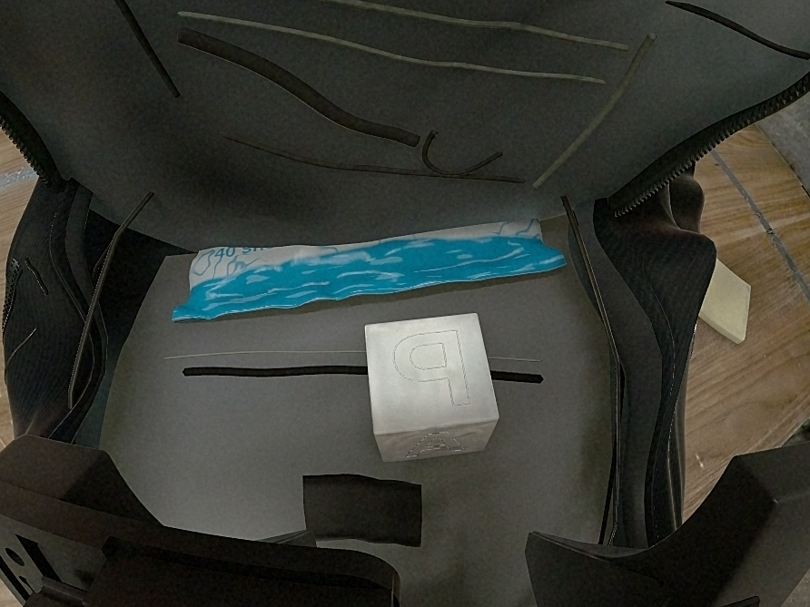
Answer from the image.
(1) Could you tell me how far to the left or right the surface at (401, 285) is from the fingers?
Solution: left 1.1 centimetres
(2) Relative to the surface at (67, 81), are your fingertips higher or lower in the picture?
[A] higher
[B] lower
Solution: [B] lower
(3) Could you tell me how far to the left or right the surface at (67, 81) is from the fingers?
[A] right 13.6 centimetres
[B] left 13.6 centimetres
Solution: [B] left 13.6 centimetres
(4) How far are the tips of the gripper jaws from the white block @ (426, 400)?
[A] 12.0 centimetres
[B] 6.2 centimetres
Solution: [B] 6.2 centimetres
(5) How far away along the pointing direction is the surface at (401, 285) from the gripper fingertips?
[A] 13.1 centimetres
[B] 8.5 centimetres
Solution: [A] 13.1 centimetres
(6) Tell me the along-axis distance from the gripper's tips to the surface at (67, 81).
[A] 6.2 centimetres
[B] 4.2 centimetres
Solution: [B] 4.2 centimetres
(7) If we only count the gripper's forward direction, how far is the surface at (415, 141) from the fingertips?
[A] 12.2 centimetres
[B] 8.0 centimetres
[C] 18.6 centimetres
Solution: [B] 8.0 centimetres
